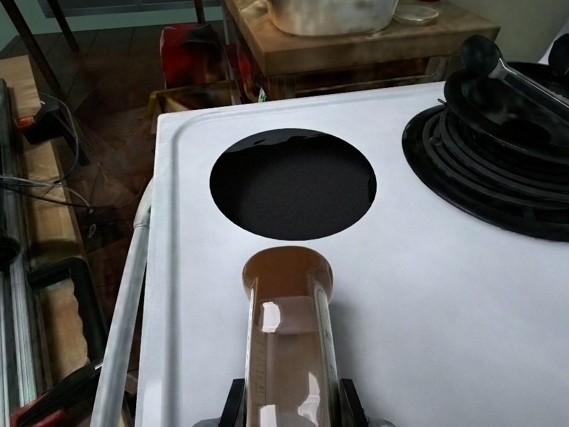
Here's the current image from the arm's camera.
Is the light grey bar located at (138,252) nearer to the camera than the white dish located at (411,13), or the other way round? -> The light grey bar is closer.
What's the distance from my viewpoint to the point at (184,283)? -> Looks like 24.7 cm.
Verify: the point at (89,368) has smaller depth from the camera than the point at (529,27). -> yes
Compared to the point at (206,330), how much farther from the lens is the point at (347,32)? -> About 38.5 cm.
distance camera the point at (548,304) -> That's 23.7 cm.
